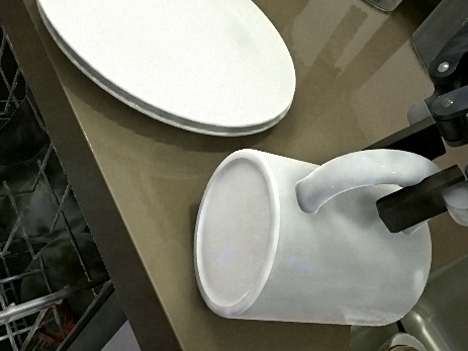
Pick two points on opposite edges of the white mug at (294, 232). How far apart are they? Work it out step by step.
True size ≈ 12.3 cm
Opposite edges: (195, 227), (430, 240)
Apparent size = √((430 − 195)² + (240 − 227)²) = 235 px
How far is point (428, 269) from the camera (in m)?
0.259
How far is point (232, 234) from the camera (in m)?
0.250
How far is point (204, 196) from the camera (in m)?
0.281
